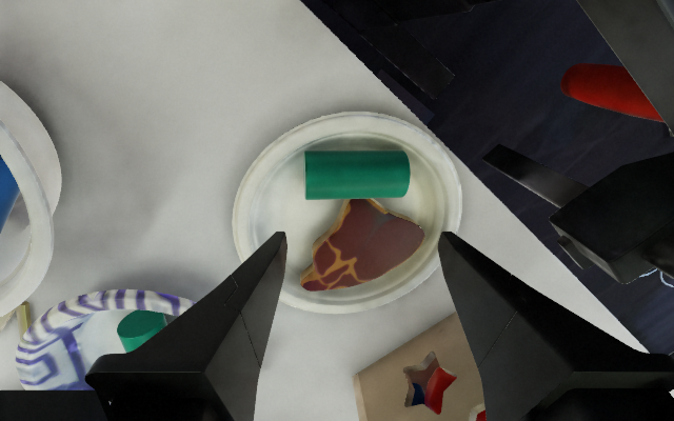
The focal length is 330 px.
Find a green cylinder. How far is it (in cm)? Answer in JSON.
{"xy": [328, 173], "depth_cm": 18.1}
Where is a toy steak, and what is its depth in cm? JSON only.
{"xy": [377, 248], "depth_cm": 22.8}
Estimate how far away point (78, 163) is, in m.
0.19
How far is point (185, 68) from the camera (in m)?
0.17
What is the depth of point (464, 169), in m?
0.23
